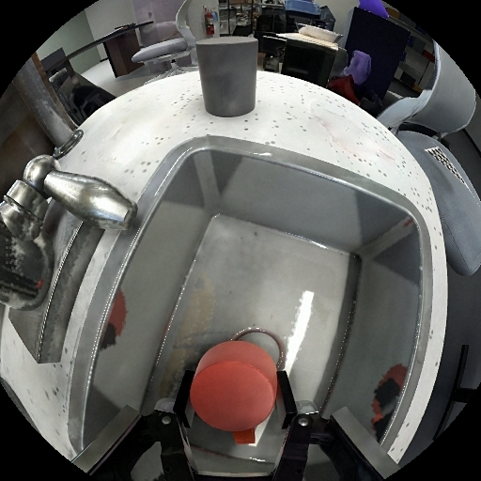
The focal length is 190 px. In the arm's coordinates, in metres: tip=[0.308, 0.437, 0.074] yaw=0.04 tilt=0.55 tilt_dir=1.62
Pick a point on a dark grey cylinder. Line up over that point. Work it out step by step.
Dark grey cylinder: at (224, 69)
Spot straight below the gripper: (236, 369)
Offset right in the picture ≈ -0.006 m
Offset up in the picture ≈ 0.178 m
Picture right, in the arm's axes = (cos(yaw), sin(yaw)) = (cos(0.04), sin(0.04)) = (0.999, 0.040)
Picture up, in the arm's axes = (-sin(yaw), cos(yaw)) = (-0.040, 0.999)
Move = offset right × picture right + offset up × picture up = -0.006 × (0.999, 0.040) + 0.178 × (-0.040, 0.999) = (-0.013, 0.178) m
Target = tip + move = (0.308, 0.437) + (-0.013, 0.178) = (0.295, 0.615) m
Length of the move = √((-0.013)² + 0.178²) = 0.178 m
Lined up already (within 0.02 m)? 0.178 ≥ 0.02, so no
